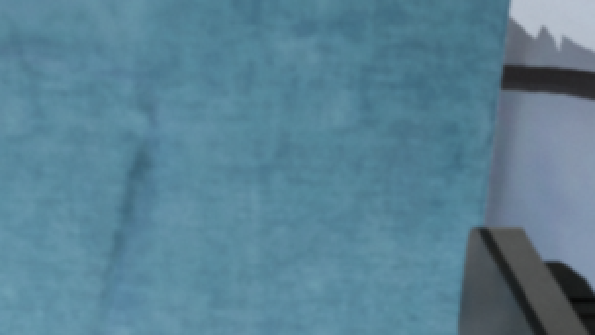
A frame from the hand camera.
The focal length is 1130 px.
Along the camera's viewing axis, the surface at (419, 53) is 47.1 cm out.
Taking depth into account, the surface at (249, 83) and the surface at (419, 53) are 7.1 cm apart.
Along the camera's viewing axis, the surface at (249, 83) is 46.8 cm out.
